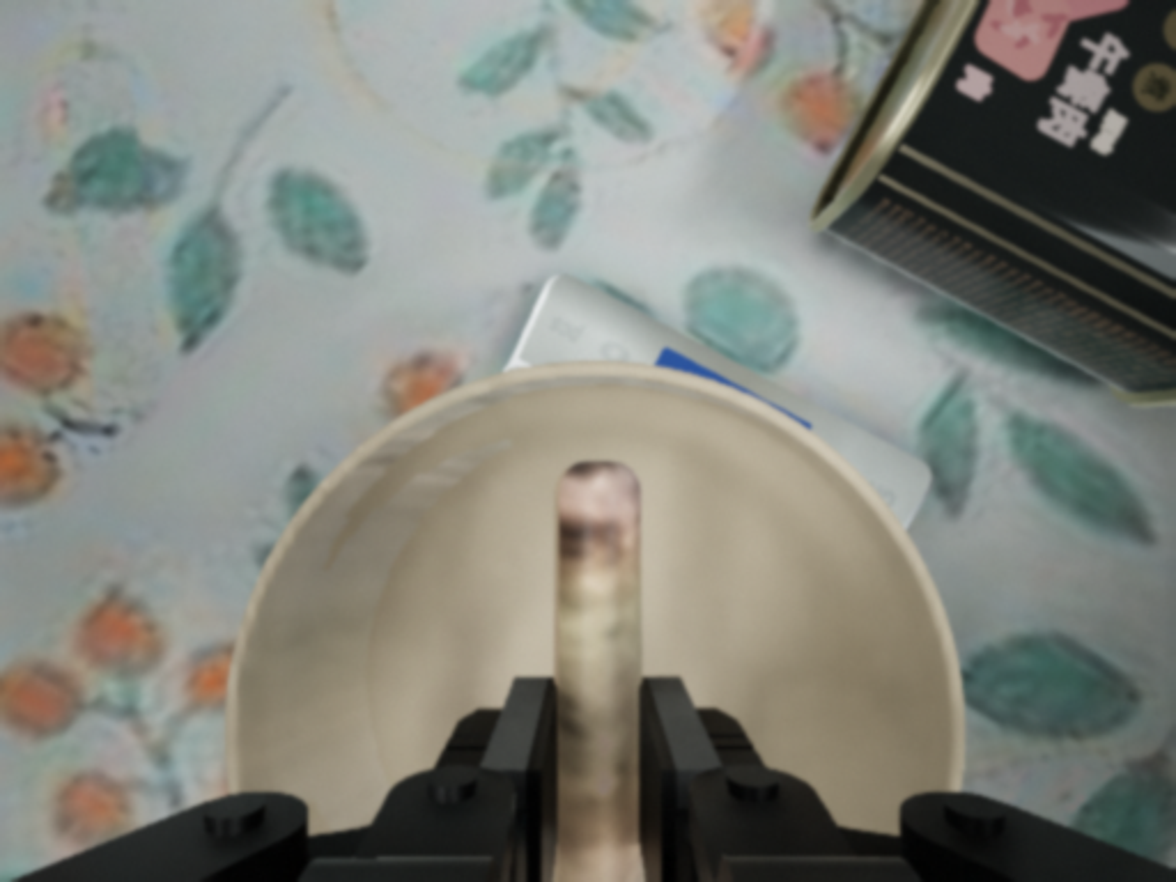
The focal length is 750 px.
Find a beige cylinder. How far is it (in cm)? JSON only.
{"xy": [602, 662], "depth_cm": 10.4}
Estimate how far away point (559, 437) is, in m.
0.148
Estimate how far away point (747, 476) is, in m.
0.144
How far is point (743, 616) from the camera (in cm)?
16.3
